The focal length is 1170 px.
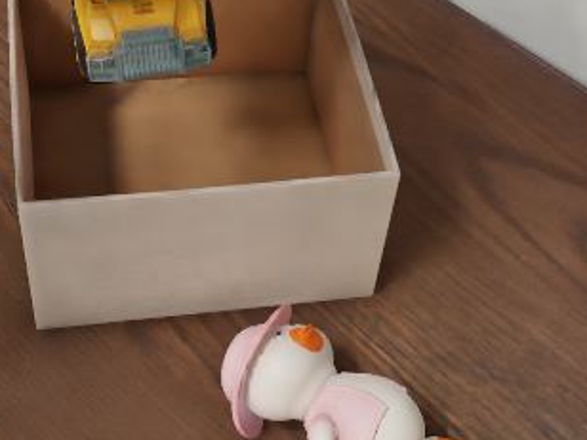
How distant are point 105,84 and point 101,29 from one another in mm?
236

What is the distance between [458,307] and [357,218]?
9.7 centimetres

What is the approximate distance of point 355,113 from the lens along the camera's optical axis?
638 mm

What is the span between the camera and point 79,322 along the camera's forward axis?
0.612 metres

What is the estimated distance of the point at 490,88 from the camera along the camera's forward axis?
29.92 inches

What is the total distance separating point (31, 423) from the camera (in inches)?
22.69

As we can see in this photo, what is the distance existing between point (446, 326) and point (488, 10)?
0.260 metres

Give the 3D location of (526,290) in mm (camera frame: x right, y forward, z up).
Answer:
(131, 657, -39)

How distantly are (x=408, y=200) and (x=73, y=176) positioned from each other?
198 mm

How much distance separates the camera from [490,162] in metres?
0.717

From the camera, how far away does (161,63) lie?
0.503 meters

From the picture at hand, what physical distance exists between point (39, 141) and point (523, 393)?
1.029ft

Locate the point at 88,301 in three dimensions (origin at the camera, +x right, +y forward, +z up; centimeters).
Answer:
(-10.5, 59.9, -4.2)

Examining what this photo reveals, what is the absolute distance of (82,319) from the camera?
0.610 metres

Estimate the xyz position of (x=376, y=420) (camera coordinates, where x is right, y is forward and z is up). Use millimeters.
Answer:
(38, 537, -91)

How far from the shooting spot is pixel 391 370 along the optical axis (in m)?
0.615

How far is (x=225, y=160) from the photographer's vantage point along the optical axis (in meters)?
0.696

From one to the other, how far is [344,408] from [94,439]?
0.413ft
